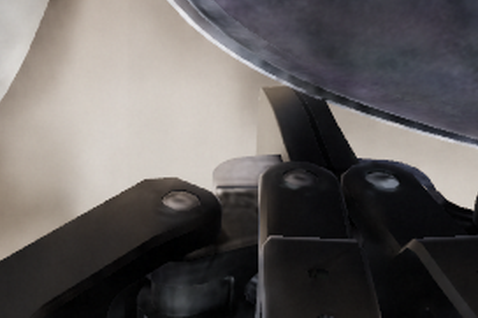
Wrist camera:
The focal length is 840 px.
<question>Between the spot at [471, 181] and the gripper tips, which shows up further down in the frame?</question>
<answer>The spot at [471, 181].</answer>
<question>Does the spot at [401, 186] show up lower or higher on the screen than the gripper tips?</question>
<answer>Lower.</answer>
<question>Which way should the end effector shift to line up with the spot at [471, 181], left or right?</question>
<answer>Right.</answer>
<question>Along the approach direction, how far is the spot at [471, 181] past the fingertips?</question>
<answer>Around 1.3 cm.</answer>
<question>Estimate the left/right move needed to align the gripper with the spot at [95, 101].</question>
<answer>3.8 cm left.</answer>
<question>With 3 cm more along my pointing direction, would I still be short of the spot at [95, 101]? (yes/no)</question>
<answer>No.</answer>
